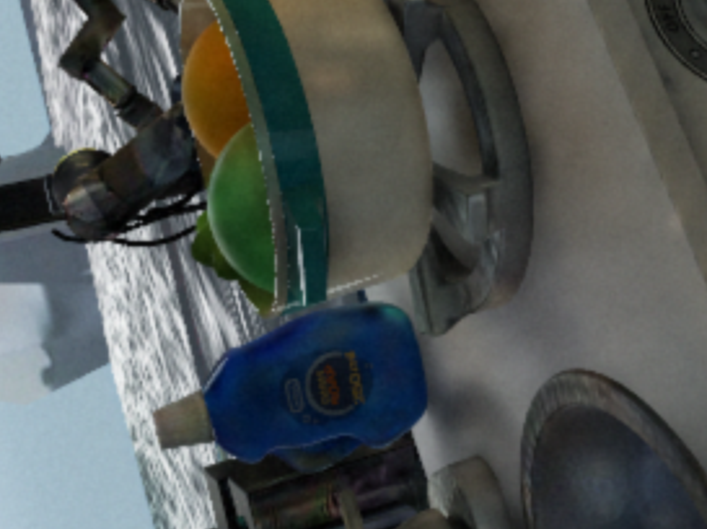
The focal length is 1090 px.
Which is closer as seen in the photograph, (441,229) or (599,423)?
(599,423)

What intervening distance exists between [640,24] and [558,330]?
0.363 ft

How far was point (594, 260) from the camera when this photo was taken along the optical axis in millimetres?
333

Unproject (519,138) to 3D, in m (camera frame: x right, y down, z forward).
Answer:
(0.055, -0.041, 0.357)

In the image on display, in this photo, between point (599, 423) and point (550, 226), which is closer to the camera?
point (550, 226)

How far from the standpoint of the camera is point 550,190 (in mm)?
351

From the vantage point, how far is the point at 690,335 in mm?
291

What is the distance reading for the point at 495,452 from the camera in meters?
0.456

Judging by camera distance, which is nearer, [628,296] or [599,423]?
[628,296]

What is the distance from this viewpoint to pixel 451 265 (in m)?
0.441

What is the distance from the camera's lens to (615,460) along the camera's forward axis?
41.7cm

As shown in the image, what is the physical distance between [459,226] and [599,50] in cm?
8.3

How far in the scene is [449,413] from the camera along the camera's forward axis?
1.646ft

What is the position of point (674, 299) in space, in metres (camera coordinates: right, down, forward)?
(0.088, 0.010, 0.295)

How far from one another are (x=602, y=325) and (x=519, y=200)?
52 mm

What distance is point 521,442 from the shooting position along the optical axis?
419mm

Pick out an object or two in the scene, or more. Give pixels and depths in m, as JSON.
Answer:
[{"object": "blue detergent bottle", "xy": [335, 361], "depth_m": 0.502}]

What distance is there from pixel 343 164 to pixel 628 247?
0.095 meters
